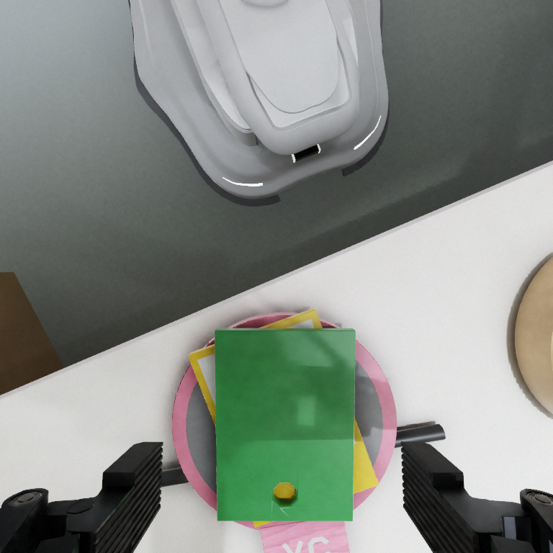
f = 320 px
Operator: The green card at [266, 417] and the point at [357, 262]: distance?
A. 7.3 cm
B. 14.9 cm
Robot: A
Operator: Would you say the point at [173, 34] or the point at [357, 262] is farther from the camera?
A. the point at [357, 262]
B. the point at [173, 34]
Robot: B
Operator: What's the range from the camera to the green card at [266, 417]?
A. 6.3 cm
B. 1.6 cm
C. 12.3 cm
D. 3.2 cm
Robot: C
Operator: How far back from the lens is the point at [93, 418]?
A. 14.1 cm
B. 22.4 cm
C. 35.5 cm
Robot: A
